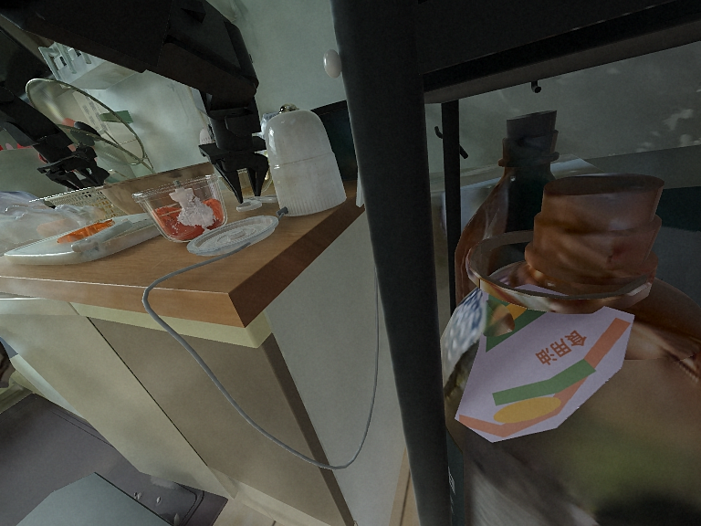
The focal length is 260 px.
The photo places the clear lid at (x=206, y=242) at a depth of 31.8 centimetres.
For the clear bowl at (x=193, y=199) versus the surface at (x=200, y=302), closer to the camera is the surface at (x=200, y=302).
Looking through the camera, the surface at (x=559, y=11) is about 7.5 centimetres away.
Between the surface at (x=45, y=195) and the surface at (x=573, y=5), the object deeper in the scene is the surface at (x=45, y=195).
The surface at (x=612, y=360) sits 10.6 centimetres from the camera.
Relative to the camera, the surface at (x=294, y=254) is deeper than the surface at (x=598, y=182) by 13.0 centimetres.
